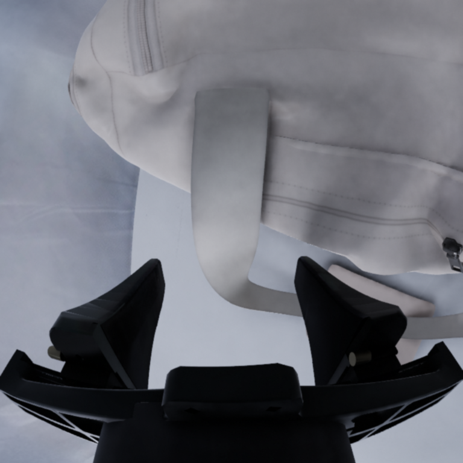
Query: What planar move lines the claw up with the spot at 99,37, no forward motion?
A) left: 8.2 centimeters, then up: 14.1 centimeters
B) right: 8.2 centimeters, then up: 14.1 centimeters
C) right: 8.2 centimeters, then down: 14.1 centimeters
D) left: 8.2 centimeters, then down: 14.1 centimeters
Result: A)
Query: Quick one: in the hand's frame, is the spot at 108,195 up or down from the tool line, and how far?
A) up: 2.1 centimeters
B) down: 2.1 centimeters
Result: B)
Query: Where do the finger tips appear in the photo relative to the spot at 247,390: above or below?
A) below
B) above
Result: B)
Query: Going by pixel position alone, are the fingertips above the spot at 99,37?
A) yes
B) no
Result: B)
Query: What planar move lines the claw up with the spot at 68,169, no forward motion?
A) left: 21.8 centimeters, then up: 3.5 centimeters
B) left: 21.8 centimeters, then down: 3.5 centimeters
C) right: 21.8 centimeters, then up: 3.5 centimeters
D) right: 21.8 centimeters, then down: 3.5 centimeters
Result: A)
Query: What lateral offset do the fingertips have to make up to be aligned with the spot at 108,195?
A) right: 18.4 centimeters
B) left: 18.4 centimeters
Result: B)
